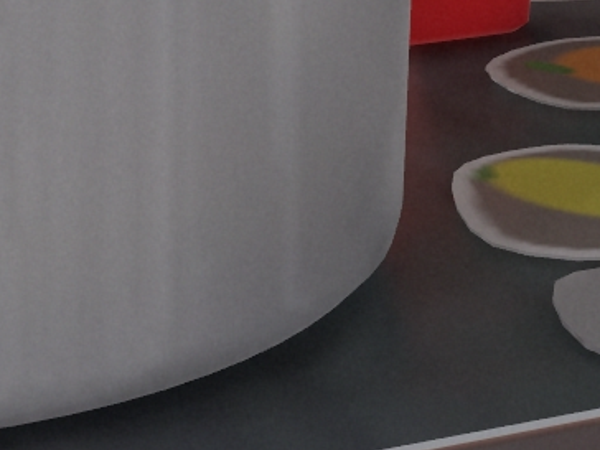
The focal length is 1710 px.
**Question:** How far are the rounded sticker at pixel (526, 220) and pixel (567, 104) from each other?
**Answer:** As the crow flies, the rounded sticker at pixel (526, 220) to pixel (567, 104) is 72 mm.

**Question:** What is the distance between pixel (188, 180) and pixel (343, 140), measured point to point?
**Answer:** The Euclidean distance from pixel (188, 180) to pixel (343, 140) measures 28 mm.

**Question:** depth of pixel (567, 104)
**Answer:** Seen from the camera, pixel (567, 104) lies at a depth of 336 mm.

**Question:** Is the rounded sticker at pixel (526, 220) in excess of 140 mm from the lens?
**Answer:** yes

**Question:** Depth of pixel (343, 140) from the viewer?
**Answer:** The camera sees pixel (343, 140) at a depth of 221 mm.

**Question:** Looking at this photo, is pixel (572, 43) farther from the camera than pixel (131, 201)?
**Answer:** yes

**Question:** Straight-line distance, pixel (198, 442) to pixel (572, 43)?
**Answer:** The segment joining pixel (198, 442) and pixel (572, 43) has a length of 210 mm.

